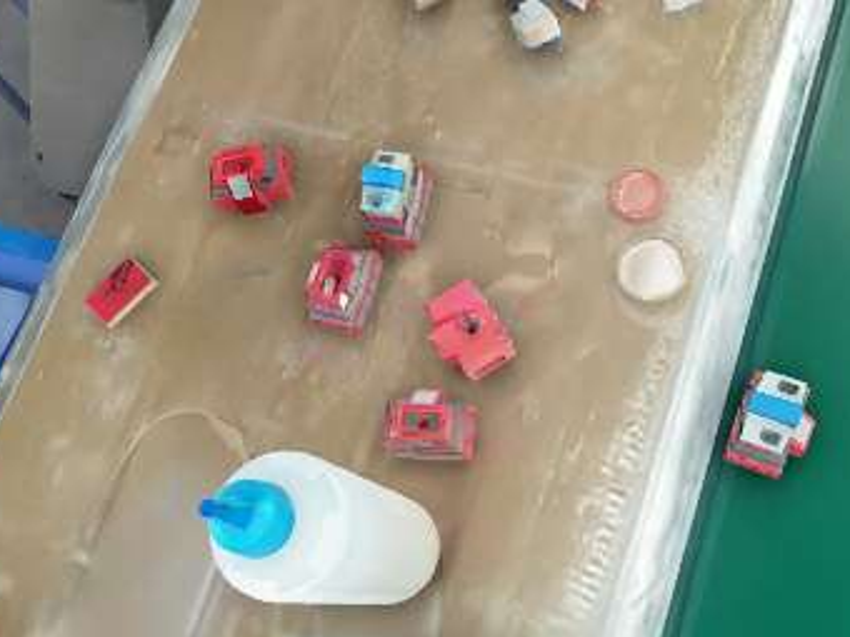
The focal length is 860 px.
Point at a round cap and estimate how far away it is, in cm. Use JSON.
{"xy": [663, 266], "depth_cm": 48.7}
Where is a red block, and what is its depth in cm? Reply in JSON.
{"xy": [478, 335], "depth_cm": 46.7}
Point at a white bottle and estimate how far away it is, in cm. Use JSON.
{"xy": [368, 543], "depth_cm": 34.9}
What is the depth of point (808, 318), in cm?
47.2
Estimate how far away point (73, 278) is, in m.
0.56
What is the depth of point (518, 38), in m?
0.54
